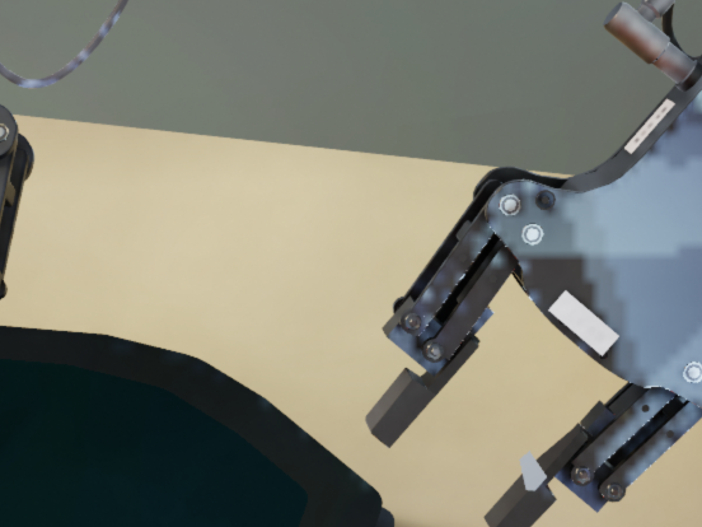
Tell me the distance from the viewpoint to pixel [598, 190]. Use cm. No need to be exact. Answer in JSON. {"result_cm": 78}
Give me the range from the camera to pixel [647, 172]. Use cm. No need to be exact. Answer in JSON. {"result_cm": 78}
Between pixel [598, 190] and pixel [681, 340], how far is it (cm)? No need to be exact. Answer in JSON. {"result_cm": 5}
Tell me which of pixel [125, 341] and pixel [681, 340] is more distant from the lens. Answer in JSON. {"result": "pixel [125, 341]"}
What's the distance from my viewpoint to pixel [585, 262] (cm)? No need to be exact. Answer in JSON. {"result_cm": 78}
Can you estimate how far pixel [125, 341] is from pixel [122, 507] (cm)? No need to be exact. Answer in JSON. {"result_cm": 8}
